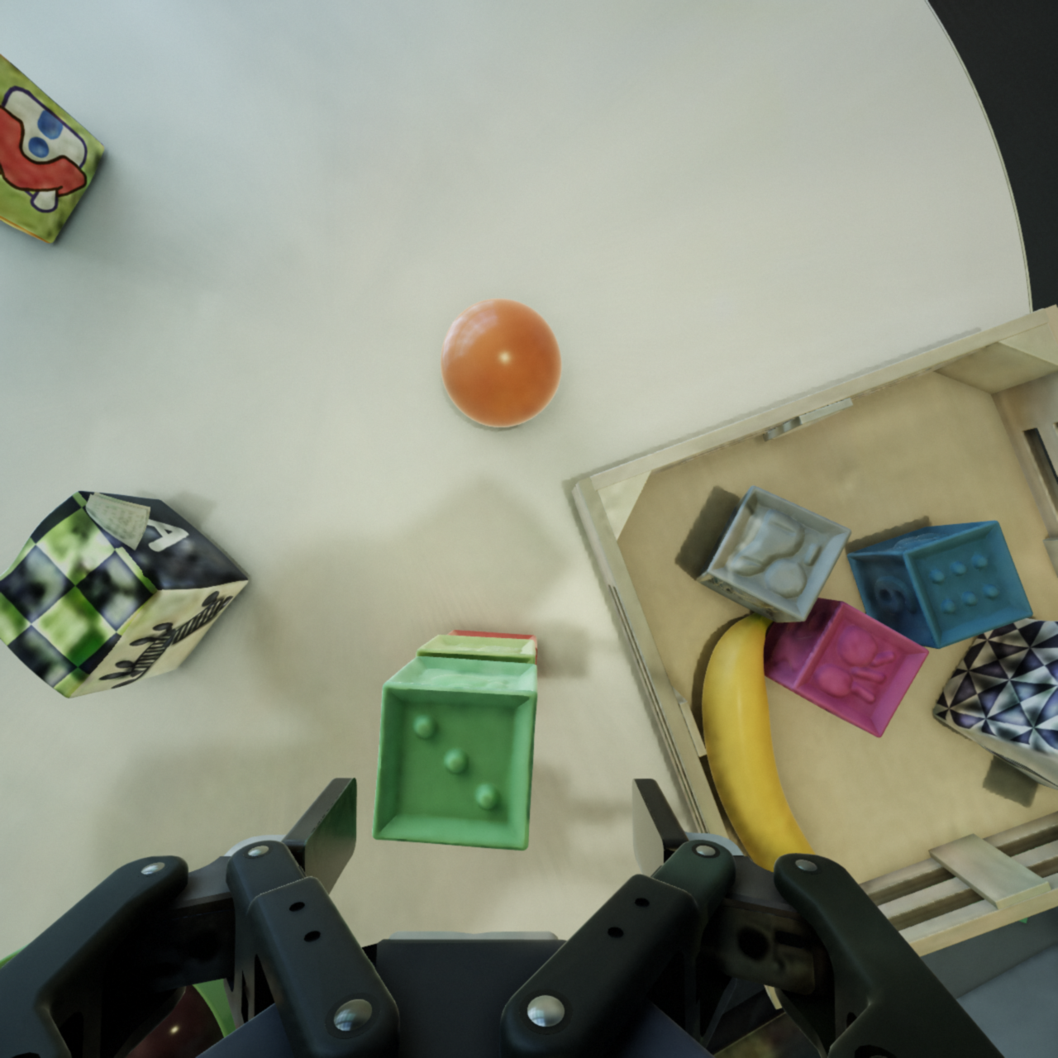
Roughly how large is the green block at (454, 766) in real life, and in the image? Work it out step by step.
Real size ≈ 7.3 cm
Edges: (449, 844), (462, 658)
Size in pixels = √((462 - 449)² + (844 - 658)²) = 186 px
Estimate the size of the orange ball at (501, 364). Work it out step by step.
Real size ≈ 6.9 cm
Edges: (501, 298), (501, 427)
Size in pixels = 427 - 298 = 129 px
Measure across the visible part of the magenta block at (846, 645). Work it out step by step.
Real size ≈ 5.5 cm
Edges: (813, 704), (865, 613)
Size in pixels = √((865 - 813)² + (704 - 613)²) = 105 px
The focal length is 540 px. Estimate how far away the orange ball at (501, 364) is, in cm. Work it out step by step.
Distance = focal length · real size / size in pixels = 540 · 6.9 / 129 = 28.9 cm
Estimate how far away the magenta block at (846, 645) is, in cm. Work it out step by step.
Distance = focal length · real size / size in pixels = 540 · 5.5 / 105 = 28.3 cm
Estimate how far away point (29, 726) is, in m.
0.352
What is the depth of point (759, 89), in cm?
36.2
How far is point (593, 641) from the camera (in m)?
0.349
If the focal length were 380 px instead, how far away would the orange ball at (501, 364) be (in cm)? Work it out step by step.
Distance = focal length · real size / size in pixels = 380 · 6.9 / 129 = 20.3 cm
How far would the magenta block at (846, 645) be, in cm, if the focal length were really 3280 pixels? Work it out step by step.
Distance = focal length · real size / size in pixels = 3280 · 5.5 / 105 = 171.8 cm
